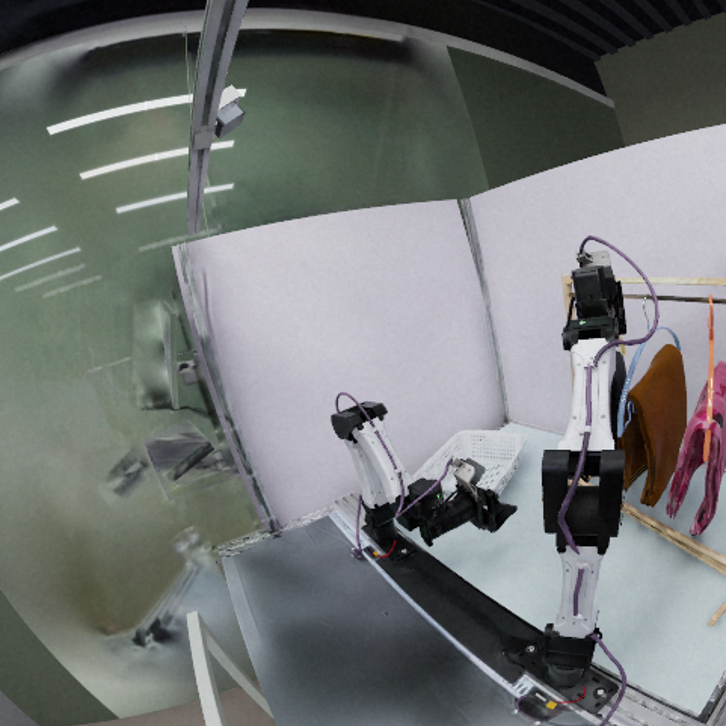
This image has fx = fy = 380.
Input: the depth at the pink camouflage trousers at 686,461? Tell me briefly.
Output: Approximately 468 mm.
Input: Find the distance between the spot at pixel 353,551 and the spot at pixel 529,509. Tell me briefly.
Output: Around 498 mm, point to point.
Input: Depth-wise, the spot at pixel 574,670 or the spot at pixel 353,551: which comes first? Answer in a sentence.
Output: The spot at pixel 574,670 is closer to the camera.
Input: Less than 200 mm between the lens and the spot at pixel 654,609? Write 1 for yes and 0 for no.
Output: 0
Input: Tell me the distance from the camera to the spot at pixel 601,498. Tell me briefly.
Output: 323 mm from the camera.
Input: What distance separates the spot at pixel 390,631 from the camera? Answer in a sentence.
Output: The spot at pixel 390,631 sits about 658 mm away.
